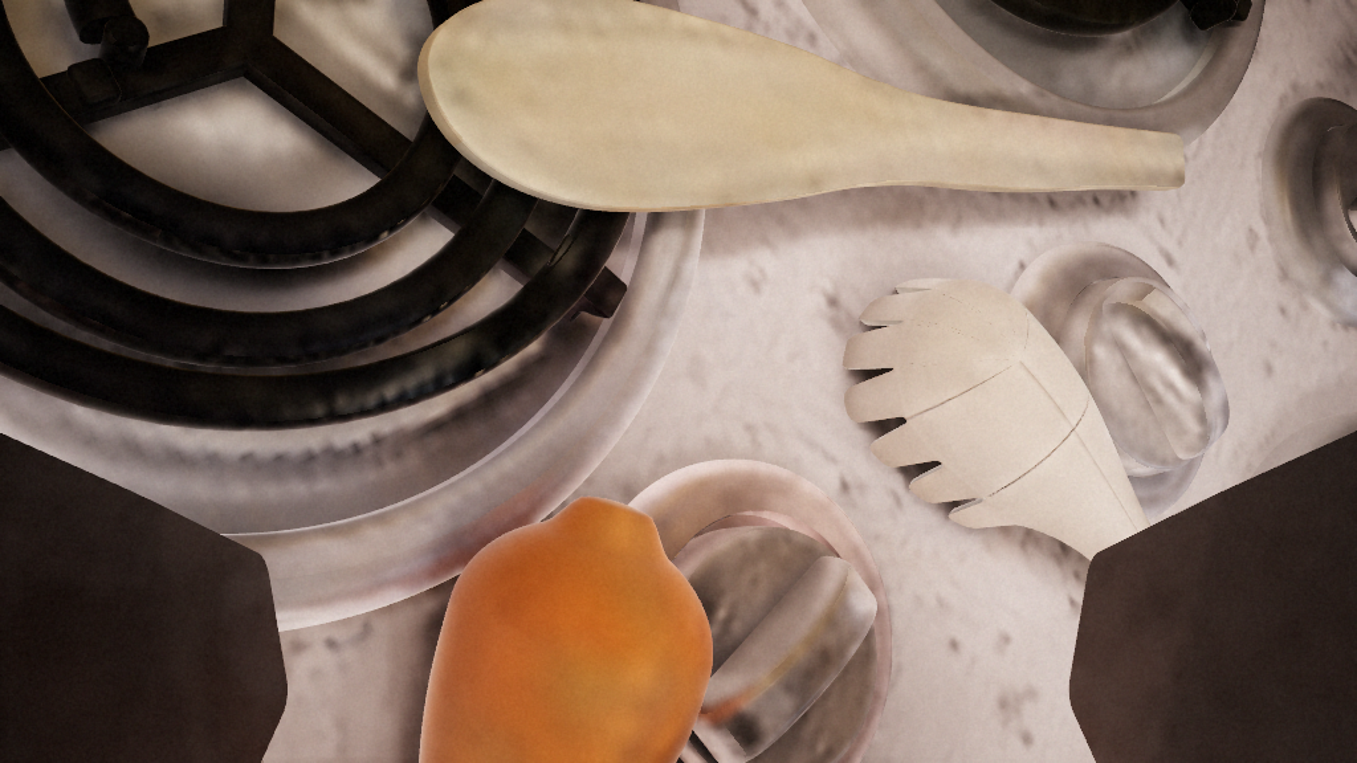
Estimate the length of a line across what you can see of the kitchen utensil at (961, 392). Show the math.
Actual span ≈ 4.8 cm
Opposite edges: (897, 294), (1058, 540)
Apparent span = √((1058 − 897)² + (540 − 294)²) = 294 px
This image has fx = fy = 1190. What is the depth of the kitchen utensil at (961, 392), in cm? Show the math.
Depth = focal length × actual span ÷ apparent span = 1190 × 4.8 ÷ 294 = 19.4 cm
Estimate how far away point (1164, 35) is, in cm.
24.2
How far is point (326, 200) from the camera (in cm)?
14.9
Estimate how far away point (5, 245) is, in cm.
12.1
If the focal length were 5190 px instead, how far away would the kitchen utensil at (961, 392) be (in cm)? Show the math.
Depth = focal length × actual span ÷ apparent span = 5190 × 4.8 ÷ 294 = 84.7 cm
